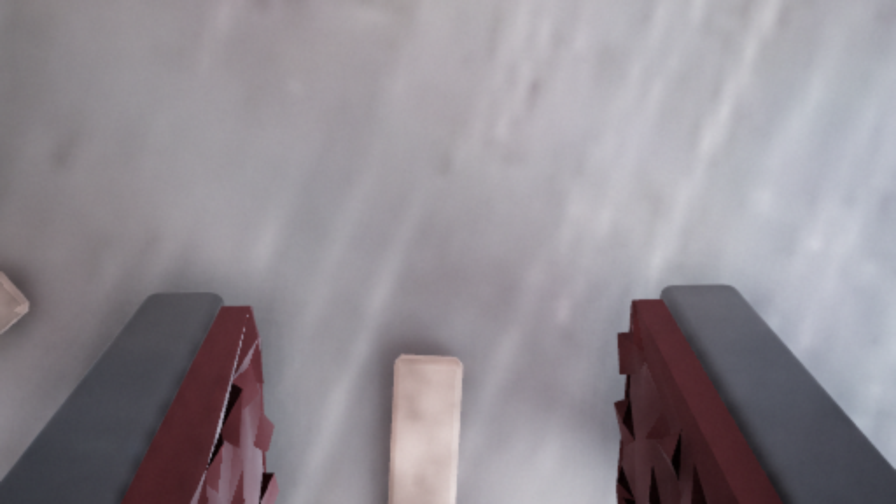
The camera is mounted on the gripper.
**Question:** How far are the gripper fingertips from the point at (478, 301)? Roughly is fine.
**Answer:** 1 cm

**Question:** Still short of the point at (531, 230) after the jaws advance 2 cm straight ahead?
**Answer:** No

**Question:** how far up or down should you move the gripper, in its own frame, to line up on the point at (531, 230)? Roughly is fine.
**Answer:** Up 1 cm

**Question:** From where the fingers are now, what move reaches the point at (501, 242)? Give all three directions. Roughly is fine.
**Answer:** Right 0 cm; up 1 cm; forward 1 cm

